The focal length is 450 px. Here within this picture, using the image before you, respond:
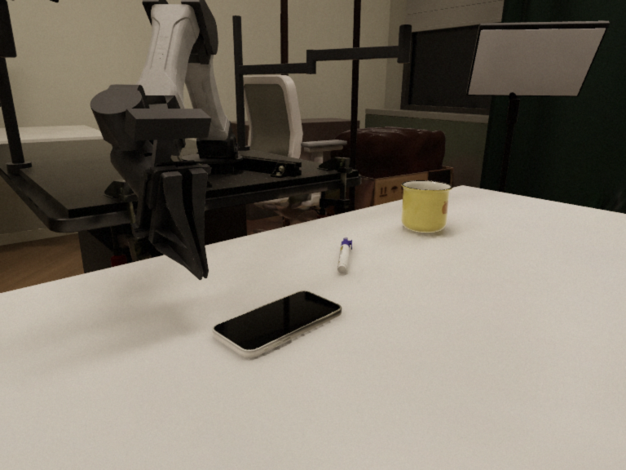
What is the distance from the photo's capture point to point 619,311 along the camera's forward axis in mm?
570

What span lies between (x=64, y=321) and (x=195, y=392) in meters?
0.226

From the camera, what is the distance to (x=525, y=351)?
48.0 cm

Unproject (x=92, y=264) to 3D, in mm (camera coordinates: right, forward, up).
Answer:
(-584, 1195, -79)

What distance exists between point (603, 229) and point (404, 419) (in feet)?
2.465

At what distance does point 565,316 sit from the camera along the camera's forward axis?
0.556 meters

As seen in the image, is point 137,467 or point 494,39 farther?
point 494,39

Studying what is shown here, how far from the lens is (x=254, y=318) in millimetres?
523

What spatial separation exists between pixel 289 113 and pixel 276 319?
1809mm

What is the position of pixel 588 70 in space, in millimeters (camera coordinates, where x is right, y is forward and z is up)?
(842, 1380, 503)

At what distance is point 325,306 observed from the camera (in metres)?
0.555

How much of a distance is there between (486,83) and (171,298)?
129.1cm

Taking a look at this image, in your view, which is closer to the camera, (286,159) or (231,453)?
(231,453)

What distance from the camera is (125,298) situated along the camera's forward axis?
0.592 meters

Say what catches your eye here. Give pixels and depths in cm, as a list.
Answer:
- yellow mug (432, 197): 84.1 cm
- black phone (262, 324): 51.0 cm

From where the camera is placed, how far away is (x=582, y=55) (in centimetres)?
134.3

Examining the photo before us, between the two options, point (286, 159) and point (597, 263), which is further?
point (286, 159)

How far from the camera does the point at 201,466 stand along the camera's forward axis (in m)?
0.330
